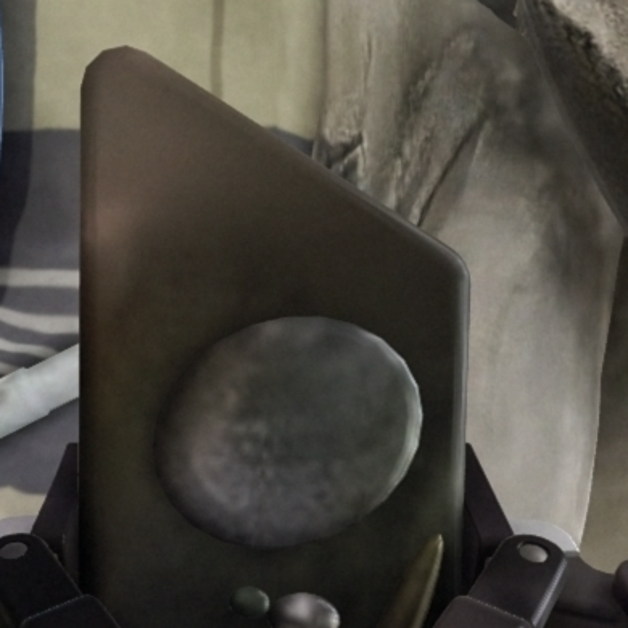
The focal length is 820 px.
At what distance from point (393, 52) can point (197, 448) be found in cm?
25.4

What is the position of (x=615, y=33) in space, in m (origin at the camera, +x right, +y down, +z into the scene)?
(0.088, -0.083, 0.254)

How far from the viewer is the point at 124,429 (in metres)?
0.16

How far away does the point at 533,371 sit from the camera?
294 millimetres

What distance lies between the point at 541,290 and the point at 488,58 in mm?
112

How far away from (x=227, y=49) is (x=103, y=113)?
199mm

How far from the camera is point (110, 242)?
0.523 feet

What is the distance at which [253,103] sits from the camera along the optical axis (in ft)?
1.14

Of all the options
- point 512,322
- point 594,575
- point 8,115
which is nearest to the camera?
point 594,575

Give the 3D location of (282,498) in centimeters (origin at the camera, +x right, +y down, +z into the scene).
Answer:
(-0.6, 3.5, 15.5)

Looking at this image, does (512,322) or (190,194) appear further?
(512,322)

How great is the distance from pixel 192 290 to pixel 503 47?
253 millimetres

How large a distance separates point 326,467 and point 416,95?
0.789ft

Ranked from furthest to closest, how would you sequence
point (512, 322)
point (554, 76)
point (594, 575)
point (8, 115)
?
point (8, 115) → point (512, 322) → point (554, 76) → point (594, 575)

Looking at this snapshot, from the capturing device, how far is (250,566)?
157 millimetres

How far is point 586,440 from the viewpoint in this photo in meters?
0.31

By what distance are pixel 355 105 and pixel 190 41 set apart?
7.5 cm

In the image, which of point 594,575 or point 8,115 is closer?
point 594,575

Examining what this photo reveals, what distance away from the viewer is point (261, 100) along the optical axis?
0.35 metres

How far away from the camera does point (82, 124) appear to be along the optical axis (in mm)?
162

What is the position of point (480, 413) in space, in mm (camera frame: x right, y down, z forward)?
(57, 34, 287)

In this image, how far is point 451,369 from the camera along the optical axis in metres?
0.16

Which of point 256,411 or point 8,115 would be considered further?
point 8,115
